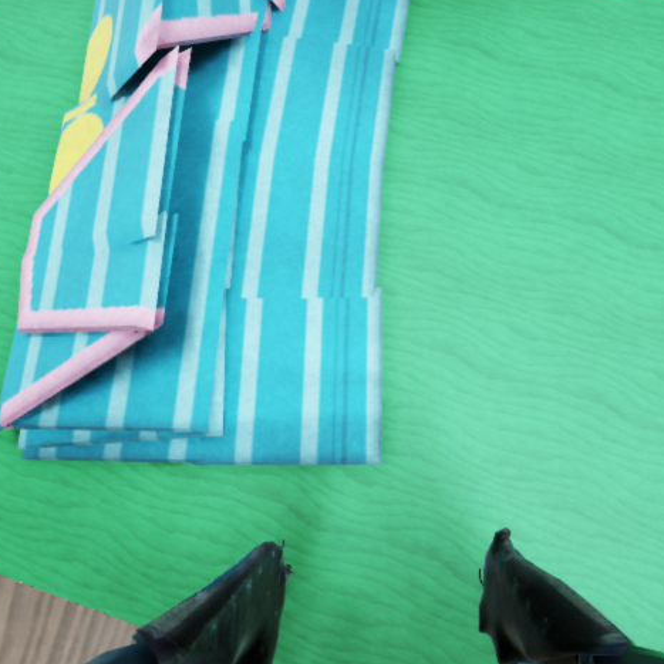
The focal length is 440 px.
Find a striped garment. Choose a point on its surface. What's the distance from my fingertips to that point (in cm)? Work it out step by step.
Where the fingertips would meet: pixel (381, 566), depth: about 9.2 cm
Striped garment: pixel (239, 113), depth: about 20.4 cm
Forward = object depth - fingertip depth = 20.4 - 9.2 = 11.2 cm
Right of the fingertips: about -6.7 cm
Down from the fingertips: about -15.9 cm
Distance = sqrt(forward^2 + right^2 + down^2) = sqrt(11.2^2 + (-6.7)^2 + (-15.9)^2) = 20.6 cm
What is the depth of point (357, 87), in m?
0.217
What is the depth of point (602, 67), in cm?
22.4
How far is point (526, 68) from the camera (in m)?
0.225
